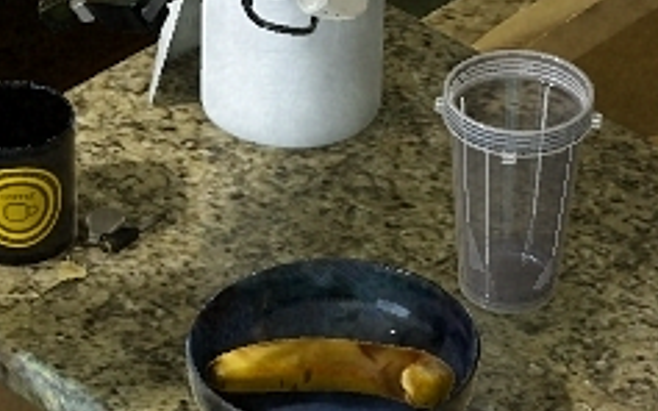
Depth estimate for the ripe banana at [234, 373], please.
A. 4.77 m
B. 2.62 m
B

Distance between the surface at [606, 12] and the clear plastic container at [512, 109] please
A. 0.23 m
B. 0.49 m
B

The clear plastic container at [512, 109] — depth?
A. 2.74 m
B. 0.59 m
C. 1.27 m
A

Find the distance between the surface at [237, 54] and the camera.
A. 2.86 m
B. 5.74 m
A

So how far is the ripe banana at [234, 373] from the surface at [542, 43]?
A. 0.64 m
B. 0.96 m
A

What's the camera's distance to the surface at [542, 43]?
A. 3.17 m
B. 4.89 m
A

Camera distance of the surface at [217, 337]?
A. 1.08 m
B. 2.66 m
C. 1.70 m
B

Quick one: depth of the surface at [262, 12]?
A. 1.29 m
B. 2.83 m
B

